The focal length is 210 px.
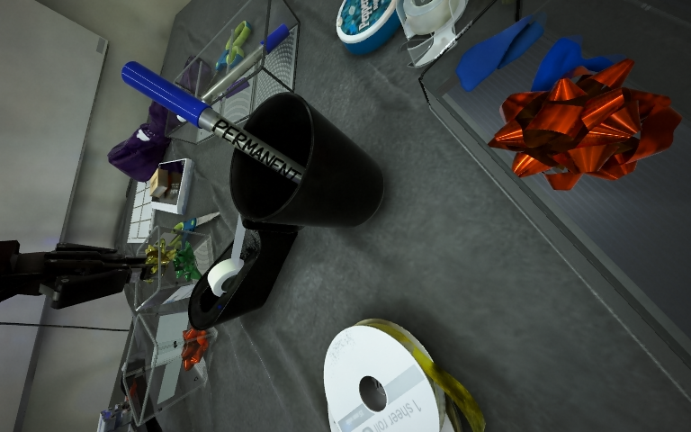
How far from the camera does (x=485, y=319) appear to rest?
0.144 meters

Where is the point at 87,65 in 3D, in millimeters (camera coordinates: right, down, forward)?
(-789, -461, 645)

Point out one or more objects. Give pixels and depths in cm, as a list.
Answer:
- clear box (178, 351): 27.2 cm
- white ribbon spool (351, 372): 14.8 cm
- permanent marker (240, 139): 14.2 cm
- orange-red bow (578, 118): 10.4 cm

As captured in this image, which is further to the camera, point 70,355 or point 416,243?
point 70,355

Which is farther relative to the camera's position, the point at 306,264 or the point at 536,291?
the point at 306,264

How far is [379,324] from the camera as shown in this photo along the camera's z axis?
159 mm

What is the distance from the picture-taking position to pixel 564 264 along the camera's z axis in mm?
126

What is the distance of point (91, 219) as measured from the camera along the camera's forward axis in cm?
73.8

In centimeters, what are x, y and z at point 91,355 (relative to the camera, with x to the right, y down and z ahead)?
(-101.0, 55.6, 83.7)

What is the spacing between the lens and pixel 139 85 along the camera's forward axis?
0.418 ft

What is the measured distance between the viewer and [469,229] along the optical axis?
0.155 m

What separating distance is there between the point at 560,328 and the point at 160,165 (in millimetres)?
770

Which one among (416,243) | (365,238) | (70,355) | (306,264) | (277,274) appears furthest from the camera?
(70,355)

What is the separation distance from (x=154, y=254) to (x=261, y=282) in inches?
8.51

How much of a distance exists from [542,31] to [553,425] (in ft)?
0.791

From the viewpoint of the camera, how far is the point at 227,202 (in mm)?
366

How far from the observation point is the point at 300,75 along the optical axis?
298 millimetres

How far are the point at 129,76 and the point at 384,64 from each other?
20.8 cm
